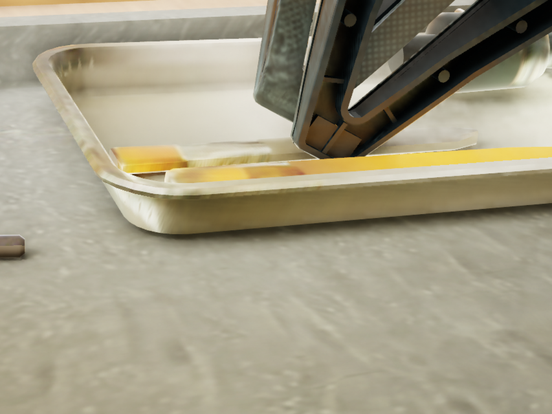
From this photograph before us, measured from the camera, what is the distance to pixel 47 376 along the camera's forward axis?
211 mm

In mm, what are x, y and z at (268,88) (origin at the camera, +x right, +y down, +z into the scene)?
(-2, -27, 300)

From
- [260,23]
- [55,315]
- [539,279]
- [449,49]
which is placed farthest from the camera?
[260,23]

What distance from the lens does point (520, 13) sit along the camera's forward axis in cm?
27.1

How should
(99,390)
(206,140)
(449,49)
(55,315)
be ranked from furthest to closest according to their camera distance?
(206,140)
(449,49)
(55,315)
(99,390)

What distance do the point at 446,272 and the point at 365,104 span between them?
4.6 cm

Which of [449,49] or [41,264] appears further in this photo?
[449,49]

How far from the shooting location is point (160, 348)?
0.221 m

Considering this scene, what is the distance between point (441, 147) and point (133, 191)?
0.086 meters

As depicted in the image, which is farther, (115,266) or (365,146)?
(365,146)

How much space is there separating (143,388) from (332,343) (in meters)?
0.035

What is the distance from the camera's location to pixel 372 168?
0.271 m

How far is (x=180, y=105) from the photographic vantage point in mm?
326

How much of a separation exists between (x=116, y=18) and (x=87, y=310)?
0.450 feet

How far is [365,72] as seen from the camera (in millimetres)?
305

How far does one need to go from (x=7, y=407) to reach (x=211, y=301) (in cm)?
4.8

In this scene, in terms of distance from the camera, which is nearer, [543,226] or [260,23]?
[543,226]

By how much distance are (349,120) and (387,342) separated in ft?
0.216

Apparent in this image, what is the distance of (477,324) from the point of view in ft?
0.774

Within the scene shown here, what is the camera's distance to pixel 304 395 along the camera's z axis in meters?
0.210

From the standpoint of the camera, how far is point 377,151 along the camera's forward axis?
0.300 m

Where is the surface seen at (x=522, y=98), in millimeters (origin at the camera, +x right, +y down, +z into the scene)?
(65, -29, 347)

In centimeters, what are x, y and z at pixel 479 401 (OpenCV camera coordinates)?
(3.3, 3.1, 21.2)
